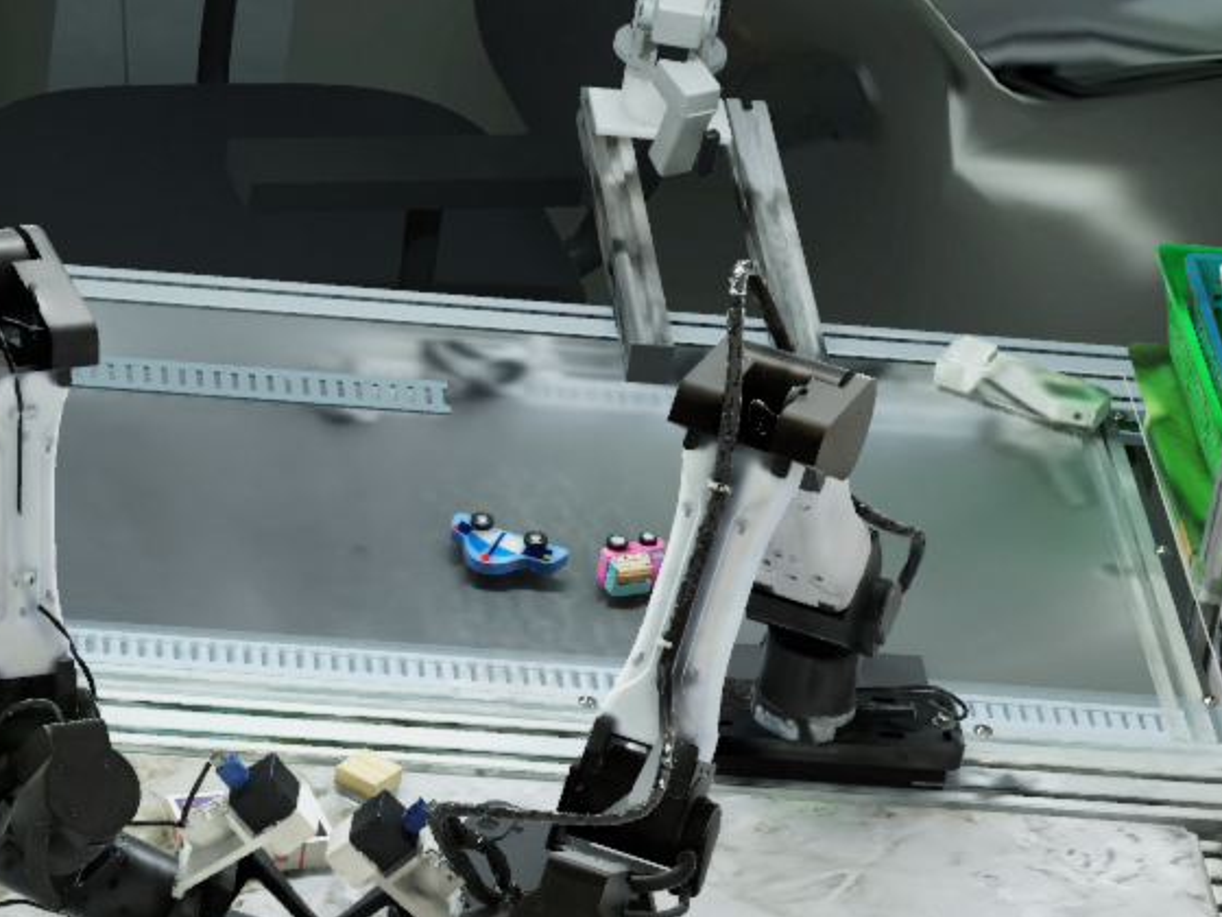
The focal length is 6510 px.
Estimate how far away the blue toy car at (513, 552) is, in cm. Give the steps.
Actual size ≈ 7.7 cm
Opposite edges: (449, 530), (560, 569)
Size in the image = √((560 − 449)² + (569 − 530)²) = 118 px
Distance from the camera = focal length × actual size / size in the image = 6510 × 7.7 / 118 = 424.8 cm
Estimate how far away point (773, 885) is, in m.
3.956
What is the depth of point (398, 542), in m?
4.250
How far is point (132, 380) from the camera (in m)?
4.384
